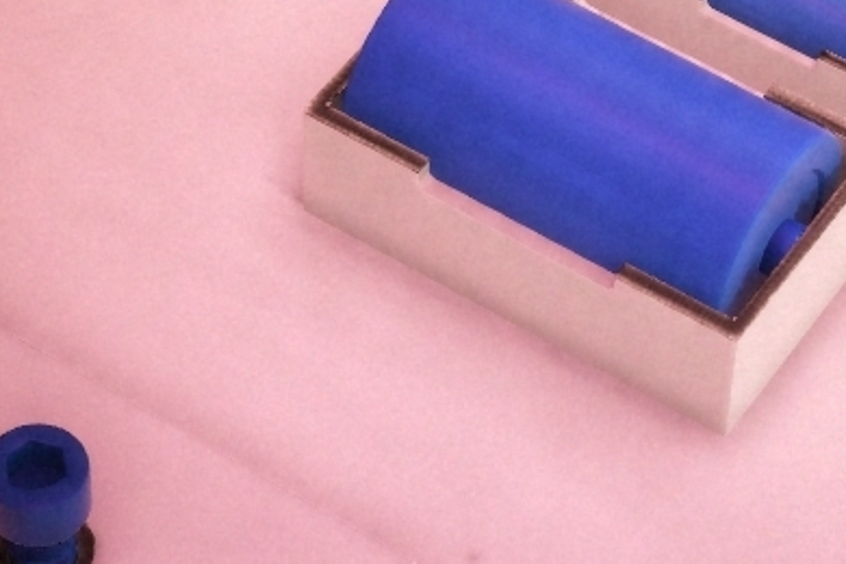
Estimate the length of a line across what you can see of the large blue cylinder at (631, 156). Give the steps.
Actual size ~ 6.1 cm
Endpoints: (373, 25), (795, 240)
Size in pixels = sqrt((795 - 373)**2 + (240 - 25)**2) = 474 px
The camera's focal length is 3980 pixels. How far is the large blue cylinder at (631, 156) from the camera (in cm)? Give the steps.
Distance from the camera = focal length * actual size / size in pixels = 3980 * 6.1 / 474 = 51.2 cm
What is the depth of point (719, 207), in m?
0.50
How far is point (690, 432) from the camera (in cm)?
51.2
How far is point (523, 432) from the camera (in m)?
0.51
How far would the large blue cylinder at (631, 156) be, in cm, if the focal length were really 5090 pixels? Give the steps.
Distance from the camera = focal length * actual size / size in pixels = 5090 * 6.1 / 474 = 65.5 cm
